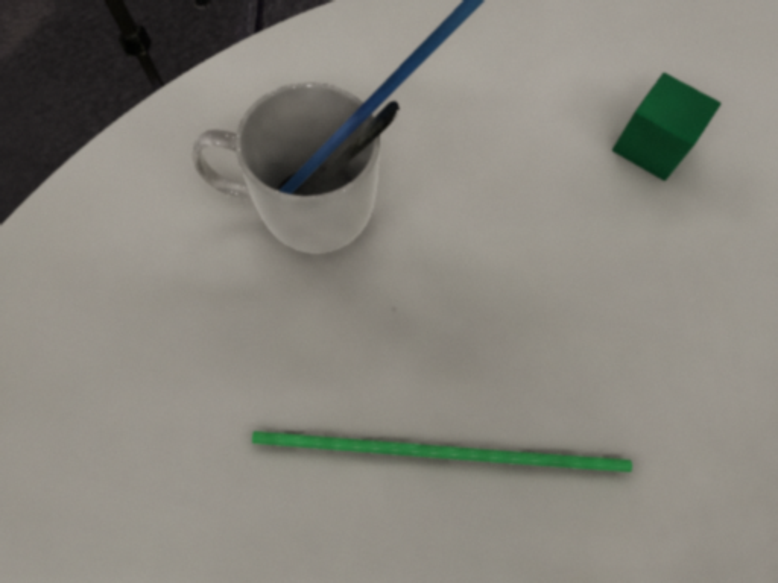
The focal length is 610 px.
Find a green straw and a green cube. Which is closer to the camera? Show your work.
Green straw: at (272, 439), depth: about 39.7 cm
Green cube: at (661, 126), depth: about 45.4 cm
Comparison: 39.7 < 45.4
Closer to the camera: green straw
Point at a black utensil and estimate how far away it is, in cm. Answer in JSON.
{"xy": [386, 111], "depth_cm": 37.2}
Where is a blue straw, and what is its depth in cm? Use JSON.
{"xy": [453, 20], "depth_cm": 33.2}
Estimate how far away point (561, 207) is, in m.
0.48
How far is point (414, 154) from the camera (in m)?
0.50
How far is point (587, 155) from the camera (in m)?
0.50
